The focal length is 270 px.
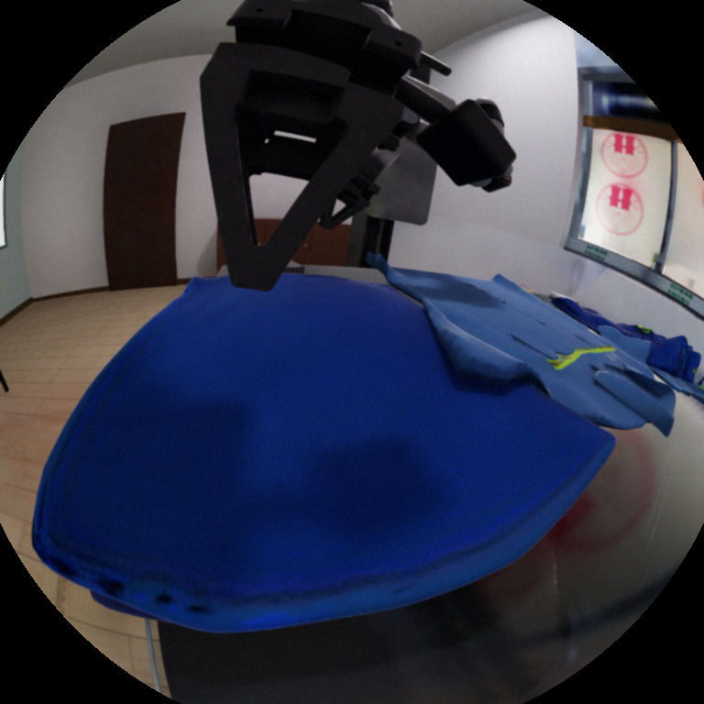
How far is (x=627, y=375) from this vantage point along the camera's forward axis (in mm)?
315

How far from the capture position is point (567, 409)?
0.479 ft

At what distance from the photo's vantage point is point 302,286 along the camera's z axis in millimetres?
307

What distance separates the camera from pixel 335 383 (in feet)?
0.534

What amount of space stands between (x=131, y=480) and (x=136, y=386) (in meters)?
0.065

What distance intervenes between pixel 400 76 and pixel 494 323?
393 mm

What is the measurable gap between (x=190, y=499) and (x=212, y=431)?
3.9 centimetres

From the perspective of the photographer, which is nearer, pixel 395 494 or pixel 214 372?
pixel 395 494

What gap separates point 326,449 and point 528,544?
0.096 m

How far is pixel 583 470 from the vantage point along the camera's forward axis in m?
0.090

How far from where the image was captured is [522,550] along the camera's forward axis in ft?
0.216

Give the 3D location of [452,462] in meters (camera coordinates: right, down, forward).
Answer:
(0.047, 0.052, 0.114)

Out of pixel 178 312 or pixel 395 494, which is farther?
pixel 178 312

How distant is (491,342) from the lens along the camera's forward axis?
31.5 centimetres

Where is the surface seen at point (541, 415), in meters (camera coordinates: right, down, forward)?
(0.123, 0.042, 0.142)

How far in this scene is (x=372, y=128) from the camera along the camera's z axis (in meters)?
0.063

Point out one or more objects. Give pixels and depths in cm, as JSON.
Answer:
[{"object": "light blue work shirt", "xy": [544, 353], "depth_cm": 29.9}]
